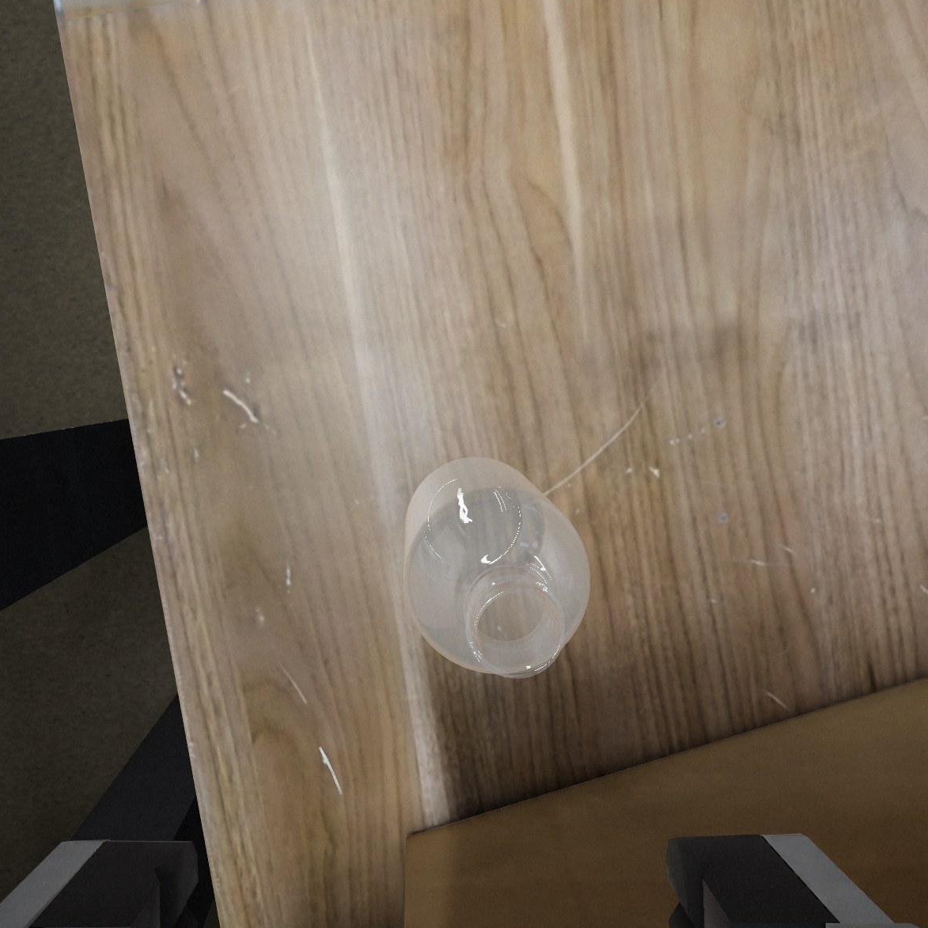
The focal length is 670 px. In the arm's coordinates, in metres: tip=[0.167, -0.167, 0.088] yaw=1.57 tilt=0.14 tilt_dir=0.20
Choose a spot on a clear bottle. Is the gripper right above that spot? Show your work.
Clear bottle: pixel (494, 563)
Spot straight below the gripper: (420, 568)
Gap right in the image ≈ 0.022 m
Gap up in the image ≈ 0.004 m
Image right, in the arm's axes = (cos(yaw), sin(yaw)) = (cos(1.57), sin(1.57)) = (0.001, 1.000)
Image up, in the arm's axes = (-sin(yaw), cos(yaw)) = (-1.000, 0.001)
Move = gap right × image right + gap up × image up = 0.022 × (0.001, 1.000) + 0.004 × (-1.000, 0.001) = (-0.004, 0.022) m
Goal = tip + move = (0.167, -0.167) + (-0.004, 0.022) = (0.163, -0.145) m
Distance to move = √((-0.004)² + 0.022²) = 0.022 m
Lined up (within 0.02 m)? 0.022 ≥ 0.02, so no
